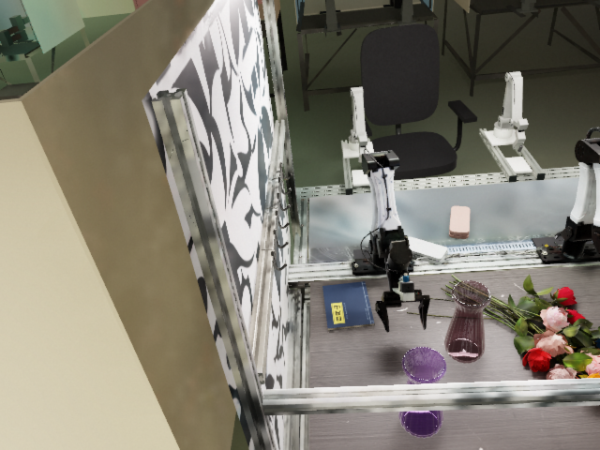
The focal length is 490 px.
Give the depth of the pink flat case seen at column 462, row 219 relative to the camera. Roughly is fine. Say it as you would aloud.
Six feet.
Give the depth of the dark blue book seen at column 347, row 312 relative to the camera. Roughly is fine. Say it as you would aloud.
Five feet.
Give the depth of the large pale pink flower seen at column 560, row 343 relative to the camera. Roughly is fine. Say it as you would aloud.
Four feet.
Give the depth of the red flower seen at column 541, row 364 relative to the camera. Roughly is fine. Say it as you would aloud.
Four feet.
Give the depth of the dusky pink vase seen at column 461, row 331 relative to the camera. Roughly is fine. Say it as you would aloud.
Four feet.
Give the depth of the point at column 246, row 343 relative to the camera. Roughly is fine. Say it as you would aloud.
Two feet.
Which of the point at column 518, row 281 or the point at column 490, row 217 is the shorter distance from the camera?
The point at column 518, row 281.
